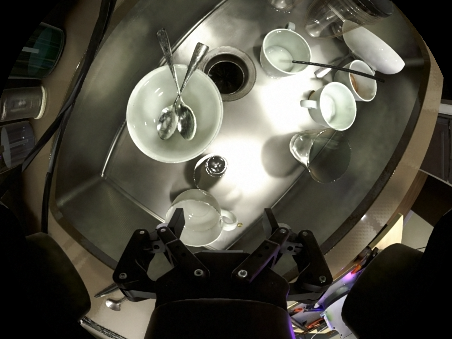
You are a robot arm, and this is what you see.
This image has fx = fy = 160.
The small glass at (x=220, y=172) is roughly 7.5 cm across.
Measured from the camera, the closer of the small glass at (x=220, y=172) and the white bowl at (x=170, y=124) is the white bowl.
